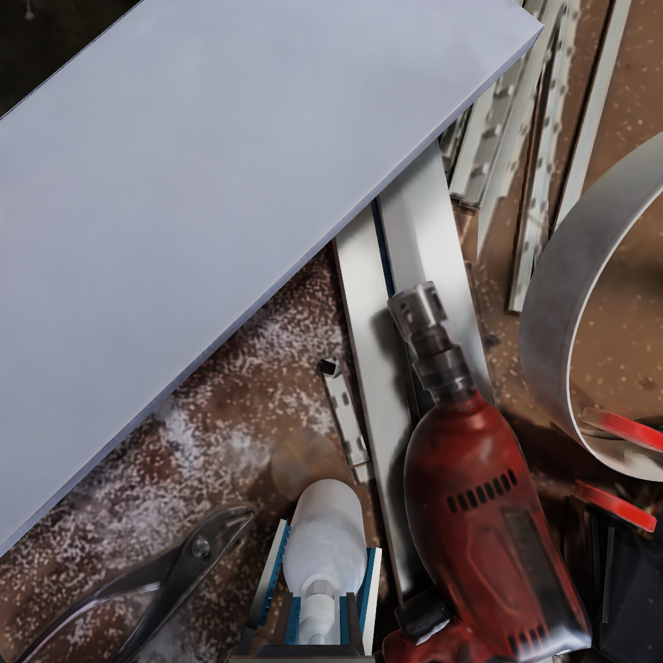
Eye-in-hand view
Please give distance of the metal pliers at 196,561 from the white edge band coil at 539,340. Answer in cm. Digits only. 28.2
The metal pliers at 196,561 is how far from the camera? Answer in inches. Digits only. 9.8
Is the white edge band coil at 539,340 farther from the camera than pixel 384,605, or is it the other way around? pixel 384,605
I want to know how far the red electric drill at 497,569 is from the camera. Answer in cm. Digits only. 19.3
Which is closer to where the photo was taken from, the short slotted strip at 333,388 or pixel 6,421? pixel 6,421
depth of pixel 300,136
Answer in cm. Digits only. 21.1
